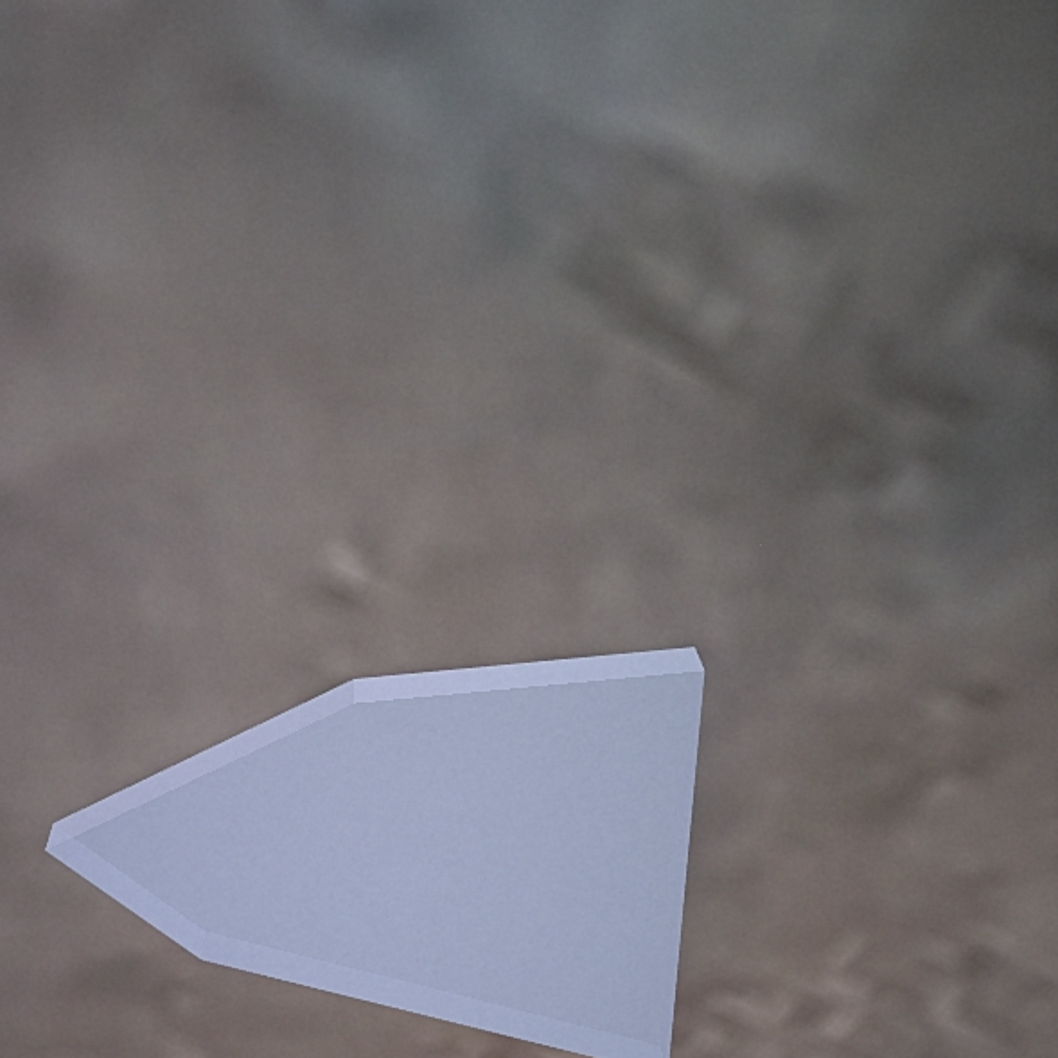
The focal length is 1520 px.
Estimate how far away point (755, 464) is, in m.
0.146
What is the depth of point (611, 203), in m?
0.134
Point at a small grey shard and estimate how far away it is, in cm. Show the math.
Position in the image: (509, 791)
Endpoints: (86, 807), (687, 861)
Size in pixels = √((687 - 86)² + (861 - 807)²) = 603 px
Real size ≈ 6.4 cm
Distance from the camera = focal length · real size / size in pixels = 1520 · 6.4 / 603 = 16.1 cm
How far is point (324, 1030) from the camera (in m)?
0.180
